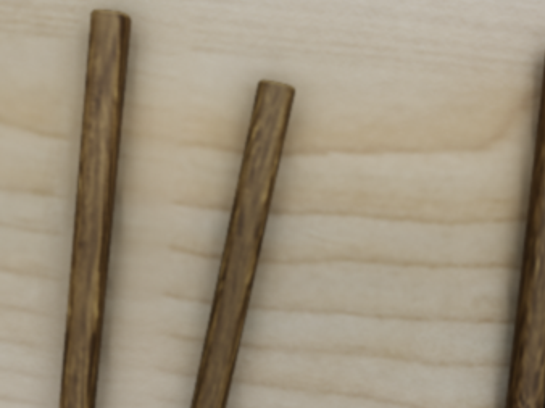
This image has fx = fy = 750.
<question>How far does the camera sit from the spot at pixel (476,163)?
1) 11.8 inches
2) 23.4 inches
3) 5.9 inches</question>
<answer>3</answer>
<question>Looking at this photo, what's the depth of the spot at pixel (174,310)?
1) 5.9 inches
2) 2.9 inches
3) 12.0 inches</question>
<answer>1</answer>
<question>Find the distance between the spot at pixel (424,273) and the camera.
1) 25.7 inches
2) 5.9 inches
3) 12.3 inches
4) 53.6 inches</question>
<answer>2</answer>
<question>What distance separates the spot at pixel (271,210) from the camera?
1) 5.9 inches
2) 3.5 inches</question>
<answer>1</answer>
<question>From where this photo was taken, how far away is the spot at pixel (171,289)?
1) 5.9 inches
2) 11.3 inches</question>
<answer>1</answer>
